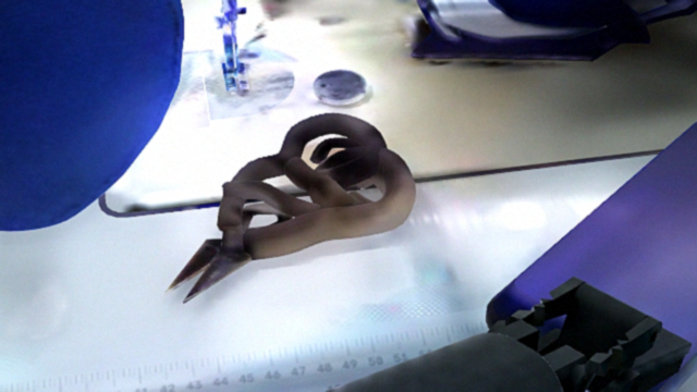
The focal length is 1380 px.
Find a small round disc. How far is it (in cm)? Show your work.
Pixel: (333, 90)
Opposite edges: (312, 87), (367, 87)
Span in pixels = 367 − 312 = 55 px
Real span ≈ 2.6 cm
Distance = focal length × real span / span in pixels = 1380 × 2.6 / 55 = 65.2 cm
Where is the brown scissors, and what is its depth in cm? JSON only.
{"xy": [219, 256], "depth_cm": 56.2}
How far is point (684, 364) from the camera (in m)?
0.510
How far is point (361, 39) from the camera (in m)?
0.695
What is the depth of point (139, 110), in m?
0.643
